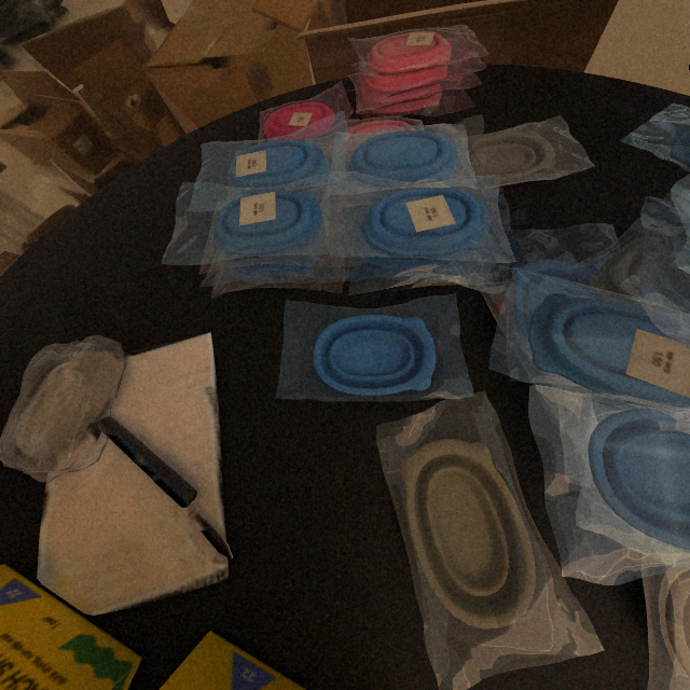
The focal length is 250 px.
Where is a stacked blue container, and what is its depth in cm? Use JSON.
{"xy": [376, 155], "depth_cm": 31.8}
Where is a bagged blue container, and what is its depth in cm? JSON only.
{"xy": [419, 343], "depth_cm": 28.2}
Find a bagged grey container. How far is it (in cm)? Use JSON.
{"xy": [475, 534], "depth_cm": 21.5}
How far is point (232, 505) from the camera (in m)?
0.257
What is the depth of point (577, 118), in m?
0.407
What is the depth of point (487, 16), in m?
0.512
